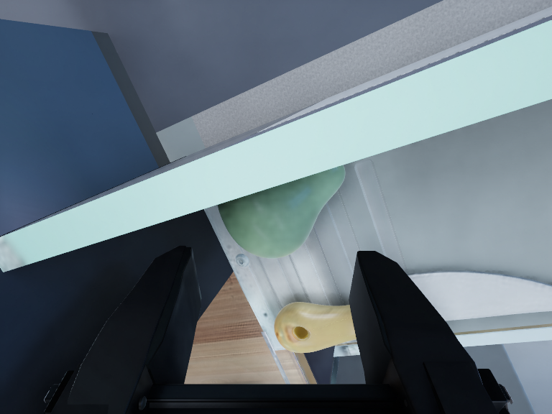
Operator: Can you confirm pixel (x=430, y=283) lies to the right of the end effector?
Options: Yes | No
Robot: Yes
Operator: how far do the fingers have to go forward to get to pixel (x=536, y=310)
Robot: 1.3 cm.
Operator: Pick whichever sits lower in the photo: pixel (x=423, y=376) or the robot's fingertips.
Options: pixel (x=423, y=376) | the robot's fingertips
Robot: pixel (x=423, y=376)
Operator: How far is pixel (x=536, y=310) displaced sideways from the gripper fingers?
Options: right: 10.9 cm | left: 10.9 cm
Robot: right: 10.9 cm
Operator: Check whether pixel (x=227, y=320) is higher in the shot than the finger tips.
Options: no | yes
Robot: no
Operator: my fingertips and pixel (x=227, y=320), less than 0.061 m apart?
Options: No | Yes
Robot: No
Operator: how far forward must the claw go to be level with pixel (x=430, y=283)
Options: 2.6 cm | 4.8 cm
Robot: 2.6 cm
